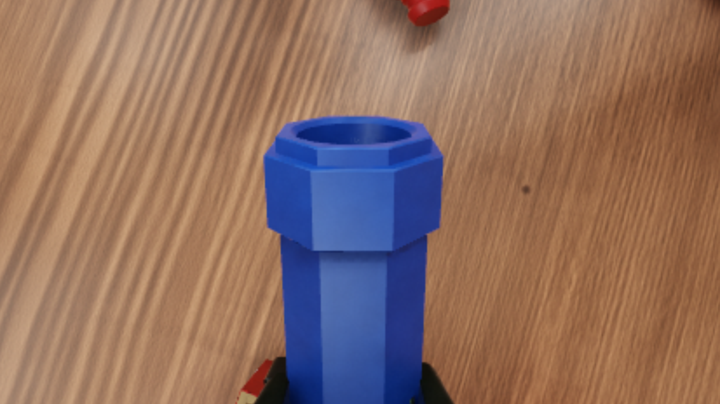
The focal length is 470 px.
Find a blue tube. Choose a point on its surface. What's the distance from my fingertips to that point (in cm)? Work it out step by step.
Where the fingertips would meet: at (355, 380), depth ≈ 10.5 cm
Blue tube: at (351, 300), depth ≈ 8.1 cm
Forward = object depth - fingertip depth = 8.1 - 10.5 = -2.4 cm
Right of the fingertips ≈ 0.0 cm
Down from the fingertips ≈ -2.5 cm
Distance = √(forward² + right² + down²) = √((-2.4)² + 0.0² + (-2.5)²) = 3.5 cm
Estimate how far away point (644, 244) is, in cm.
21.6
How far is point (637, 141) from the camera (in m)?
0.222
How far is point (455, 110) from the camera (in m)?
0.228
